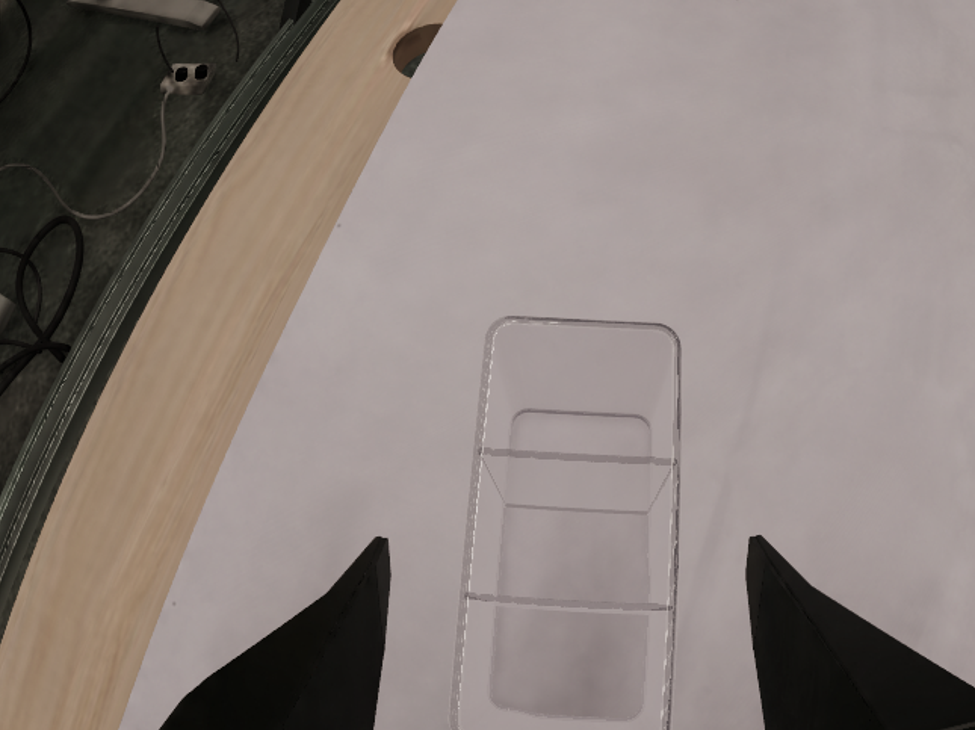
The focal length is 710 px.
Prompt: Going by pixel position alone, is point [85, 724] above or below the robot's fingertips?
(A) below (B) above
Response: (A) below

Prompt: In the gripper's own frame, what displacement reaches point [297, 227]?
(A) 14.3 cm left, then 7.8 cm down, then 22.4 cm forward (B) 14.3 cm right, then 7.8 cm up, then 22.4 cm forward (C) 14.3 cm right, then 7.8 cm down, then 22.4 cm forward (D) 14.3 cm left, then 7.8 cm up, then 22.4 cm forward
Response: (D) 14.3 cm left, then 7.8 cm up, then 22.4 cm forward

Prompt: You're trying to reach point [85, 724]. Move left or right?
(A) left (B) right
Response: (A) left

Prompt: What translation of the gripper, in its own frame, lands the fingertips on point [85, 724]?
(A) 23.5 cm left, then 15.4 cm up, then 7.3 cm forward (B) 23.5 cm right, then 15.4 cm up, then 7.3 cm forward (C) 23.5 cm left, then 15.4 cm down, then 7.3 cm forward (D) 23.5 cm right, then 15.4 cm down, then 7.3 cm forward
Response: (C) 23.5 cm left, then 15.4 cm down, then 7.3 cm forward

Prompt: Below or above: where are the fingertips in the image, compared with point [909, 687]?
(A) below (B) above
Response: (B) above

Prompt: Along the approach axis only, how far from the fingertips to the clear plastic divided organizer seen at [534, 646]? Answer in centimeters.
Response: 0.7 cm

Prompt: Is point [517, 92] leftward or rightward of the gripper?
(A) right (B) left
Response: (B) left

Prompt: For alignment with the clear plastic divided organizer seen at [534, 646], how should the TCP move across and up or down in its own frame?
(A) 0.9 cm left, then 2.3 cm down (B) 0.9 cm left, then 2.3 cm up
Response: (A) 0.9 cm left, then 2.3 cm down

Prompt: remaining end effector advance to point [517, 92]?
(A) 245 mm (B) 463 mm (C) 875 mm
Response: (A) 245 mm

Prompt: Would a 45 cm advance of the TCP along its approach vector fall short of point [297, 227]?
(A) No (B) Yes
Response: (A) No

